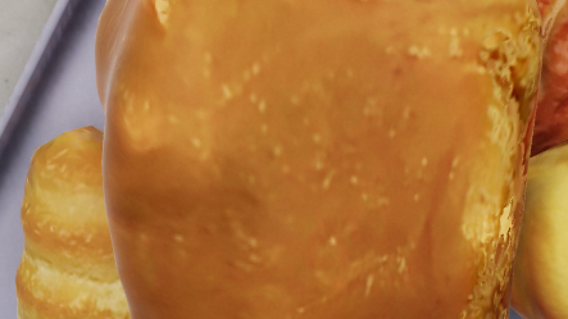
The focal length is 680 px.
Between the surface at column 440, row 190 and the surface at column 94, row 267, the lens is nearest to the surface at column 440, row 190.
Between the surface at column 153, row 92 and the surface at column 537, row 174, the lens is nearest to the surface at column 153, row 92.
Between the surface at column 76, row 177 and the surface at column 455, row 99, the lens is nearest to the surface at column 455, row 99.
